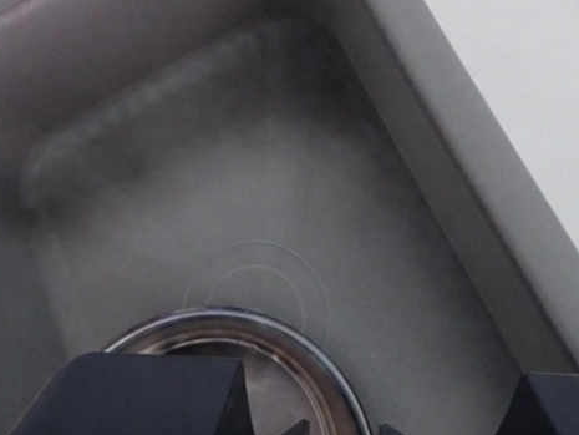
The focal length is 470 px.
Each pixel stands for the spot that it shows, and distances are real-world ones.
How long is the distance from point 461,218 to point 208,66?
12.3cm

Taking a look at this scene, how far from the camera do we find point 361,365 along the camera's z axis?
0.17 m

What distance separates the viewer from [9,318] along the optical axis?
0.18m

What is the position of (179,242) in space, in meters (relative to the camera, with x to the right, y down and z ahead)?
(-0.043, 0.008, 0.192)

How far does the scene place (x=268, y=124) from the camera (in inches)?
7.34

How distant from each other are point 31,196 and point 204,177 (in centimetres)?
7.6

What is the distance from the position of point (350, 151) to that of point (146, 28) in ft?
0.29

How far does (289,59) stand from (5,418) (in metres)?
0.16

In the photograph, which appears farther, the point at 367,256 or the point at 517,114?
the point at 367,256

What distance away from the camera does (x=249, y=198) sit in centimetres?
18.6

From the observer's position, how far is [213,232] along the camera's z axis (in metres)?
0.19

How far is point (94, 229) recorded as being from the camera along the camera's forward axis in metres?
0.20

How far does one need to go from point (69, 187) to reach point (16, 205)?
0.067ft

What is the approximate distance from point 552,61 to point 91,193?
0.18 m

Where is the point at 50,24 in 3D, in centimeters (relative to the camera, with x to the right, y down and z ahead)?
(-7.4, -6.1, 14.4)

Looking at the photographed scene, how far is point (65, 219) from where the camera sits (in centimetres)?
20.4

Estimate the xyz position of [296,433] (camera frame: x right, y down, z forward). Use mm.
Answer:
(3, 55, 128)

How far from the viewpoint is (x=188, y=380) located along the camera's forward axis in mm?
51

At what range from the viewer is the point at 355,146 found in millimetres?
178
